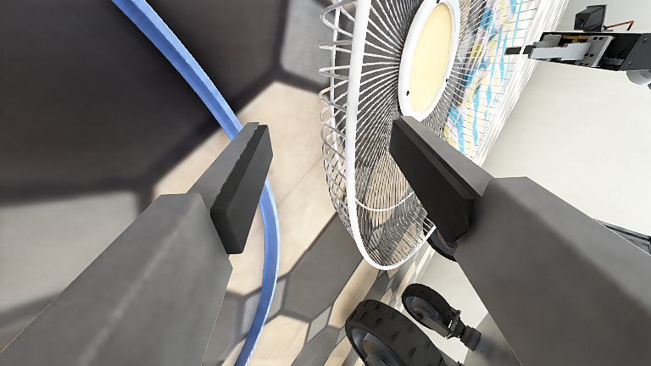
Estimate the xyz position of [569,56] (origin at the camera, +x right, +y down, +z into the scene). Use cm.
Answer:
(36.7, -19.1, 33.2)

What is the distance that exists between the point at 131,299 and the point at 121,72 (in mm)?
95

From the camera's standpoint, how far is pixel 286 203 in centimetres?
17.2

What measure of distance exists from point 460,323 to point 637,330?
84.4 cm

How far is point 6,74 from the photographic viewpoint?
64 millimetres

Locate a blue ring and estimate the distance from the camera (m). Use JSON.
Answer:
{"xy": [209, 97], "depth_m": 0.098}

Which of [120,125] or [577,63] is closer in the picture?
[120,125]

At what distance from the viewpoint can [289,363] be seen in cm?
28.7

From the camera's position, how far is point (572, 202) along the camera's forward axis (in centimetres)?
110.5

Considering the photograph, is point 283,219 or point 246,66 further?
point 283,219

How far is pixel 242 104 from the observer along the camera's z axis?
4.63 inches

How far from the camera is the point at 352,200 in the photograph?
10.6 centimetres

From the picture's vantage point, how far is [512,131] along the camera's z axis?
144.9 centimetres

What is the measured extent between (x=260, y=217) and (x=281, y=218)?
21 mm

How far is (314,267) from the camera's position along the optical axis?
243 mm

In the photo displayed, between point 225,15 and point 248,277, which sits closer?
point 225,15

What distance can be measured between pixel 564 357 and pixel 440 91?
321 mm

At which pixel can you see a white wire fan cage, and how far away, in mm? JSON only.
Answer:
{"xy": [429, 61], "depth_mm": 247}

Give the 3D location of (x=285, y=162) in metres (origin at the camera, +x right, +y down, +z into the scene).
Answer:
(-0.028, -0.015, 0.155)
